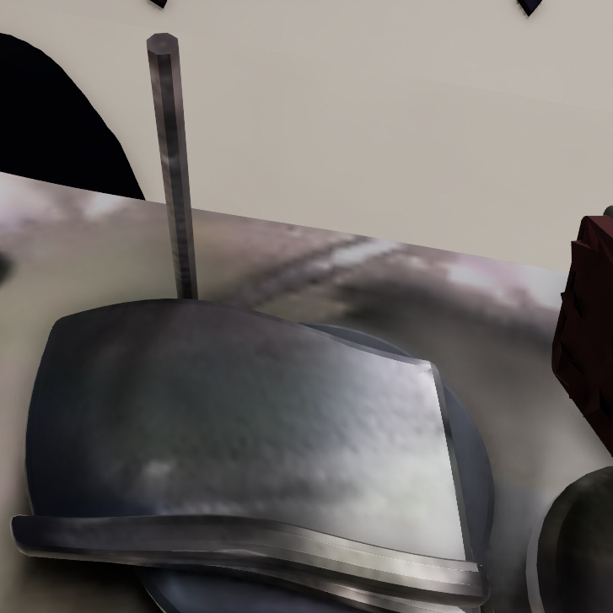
the spot at 111,187 left or right of hand: left
fingertips → the spot at 119,117: 0.37 m
the spot at 464,119 approach-axis distance ahead of gripper: 0.36 m
the spot at 464,119 lateral offset from the jaws: 0.12 m right
the spot at 111,187 offset from the fingertips along pointing direction: 0.30 m
